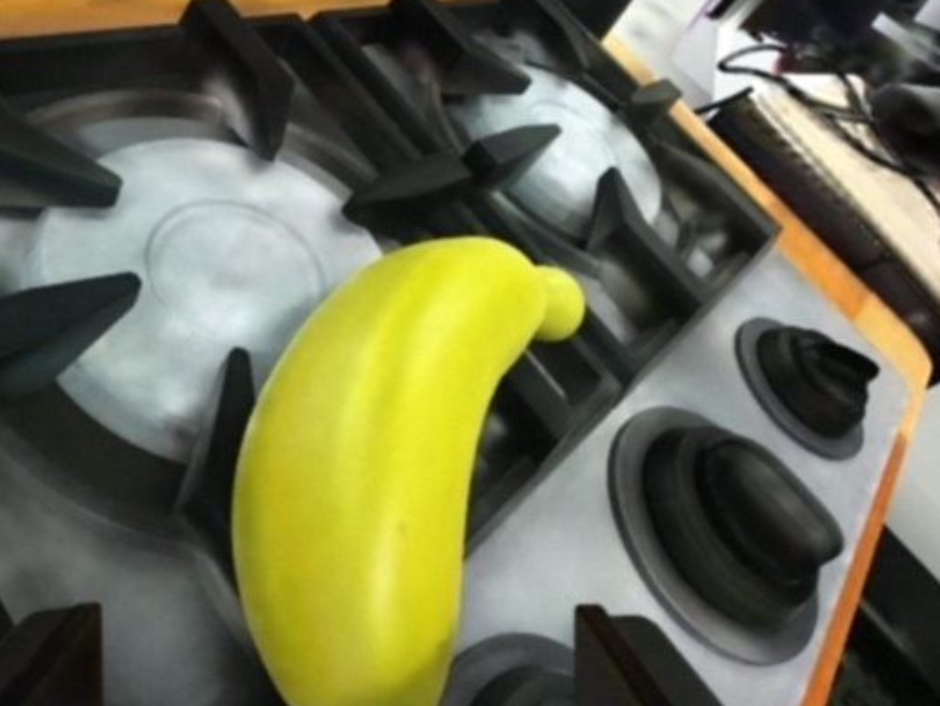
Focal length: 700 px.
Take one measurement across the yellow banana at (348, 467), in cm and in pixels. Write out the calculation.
Physical size ≈ 2.8 cm
Opposite edges: (246, 429), (465, 511)
Size in pixels = √((465 - 246)² + (511 - 429)²) = 234 px
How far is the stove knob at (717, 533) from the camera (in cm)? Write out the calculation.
Physical size ≈ 3.3 cm
Opposite edges: (679, 572), (786, 466)
Size in pixels = √((786 - 679)² + (572 - 466)²) = 151 px
Depth = focal length · physical size / size in pixels = 700 · 3.3 / 151 = 15.3 cm
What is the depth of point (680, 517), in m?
0.150
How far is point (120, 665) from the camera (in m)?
0.099
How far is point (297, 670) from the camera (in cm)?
7.3
